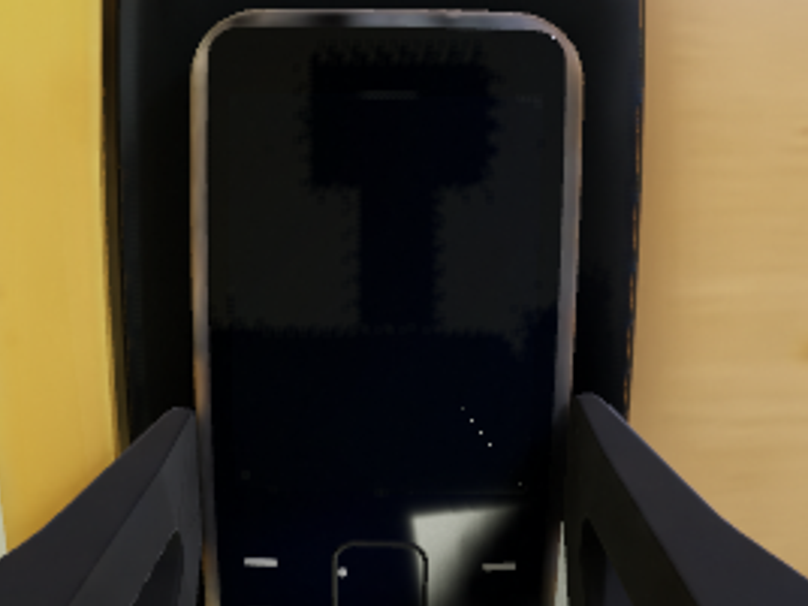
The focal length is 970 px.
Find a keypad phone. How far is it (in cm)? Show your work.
Location: (348, 517)
Edge pixels: (195, 417), (569, 417)
Size in the image = 569 − 195 = 374 px
Physical size ≈ 4.4 cm
Distance from the camera = focal length × physical size / size in the image = 970 × 4.4 / 374 = 11.4 cm
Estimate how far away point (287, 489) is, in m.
0.11
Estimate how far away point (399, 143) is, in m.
0.11
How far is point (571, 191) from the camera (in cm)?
10.7
